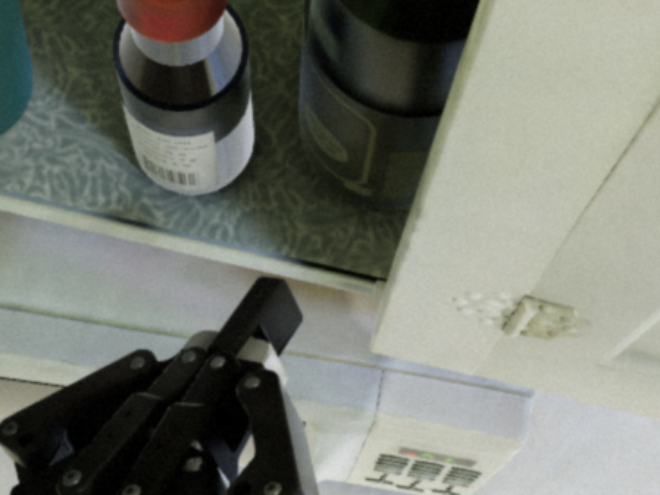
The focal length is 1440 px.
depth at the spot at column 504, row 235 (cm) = 41.3
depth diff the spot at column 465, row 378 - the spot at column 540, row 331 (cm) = 17.9
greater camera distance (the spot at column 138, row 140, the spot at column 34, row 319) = spot at column 34, row 319
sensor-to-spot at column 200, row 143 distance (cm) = 53.3
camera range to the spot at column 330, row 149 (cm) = 55.5
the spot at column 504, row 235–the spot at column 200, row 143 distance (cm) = 15.9
